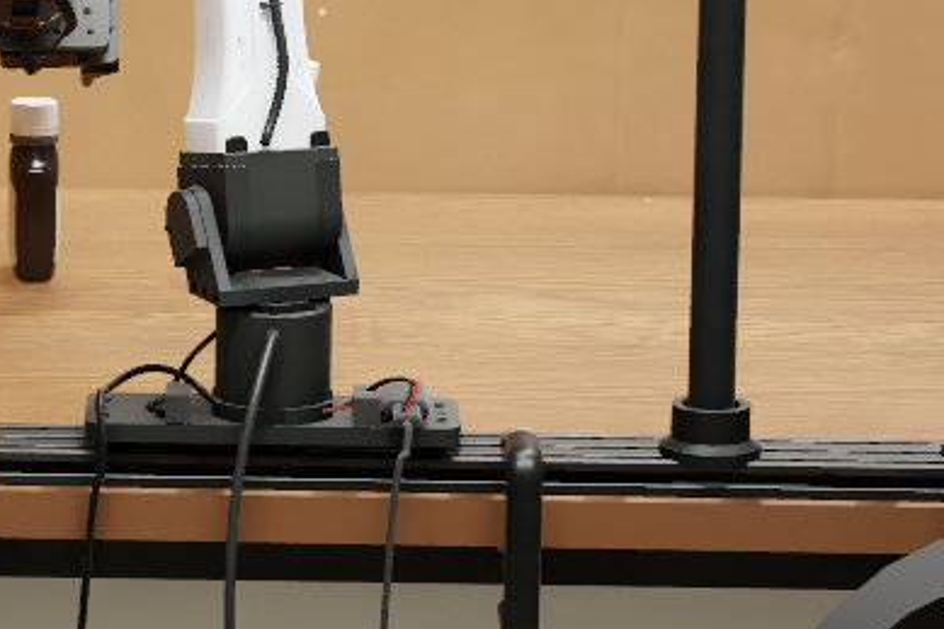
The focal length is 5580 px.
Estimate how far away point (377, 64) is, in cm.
373.7
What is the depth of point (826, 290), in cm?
345.9
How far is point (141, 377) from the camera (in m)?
3.222
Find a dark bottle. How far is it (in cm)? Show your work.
Location: (32, 265)
Edge pixels: (33, 131), (33, 283)
Size in pixels = 283 - 131 = 152 px
Real size ≈ 9.4 cm
Depth = focal length × real size / size in pixels = 5580 × 9.4 / 152 = 345.1 cm
